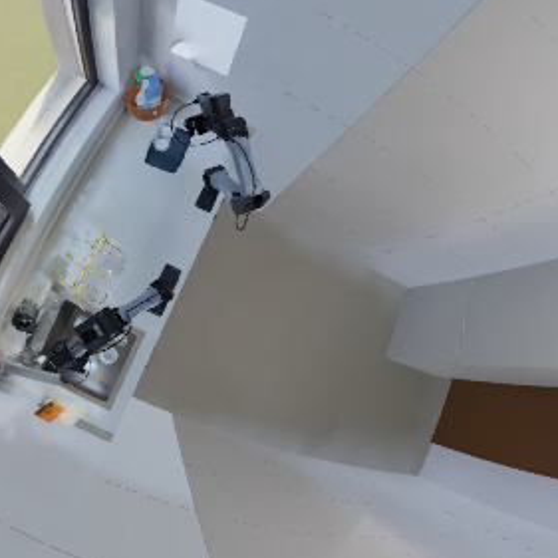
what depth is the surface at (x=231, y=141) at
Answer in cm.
95.2 centimetres
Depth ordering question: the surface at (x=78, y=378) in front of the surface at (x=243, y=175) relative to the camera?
no
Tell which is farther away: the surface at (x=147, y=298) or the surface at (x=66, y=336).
the surface at (x=66, y=336)
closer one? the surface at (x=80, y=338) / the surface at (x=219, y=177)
the surface at (x=80, y=338)
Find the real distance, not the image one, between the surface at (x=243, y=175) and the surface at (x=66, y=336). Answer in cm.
104.6 centimetres
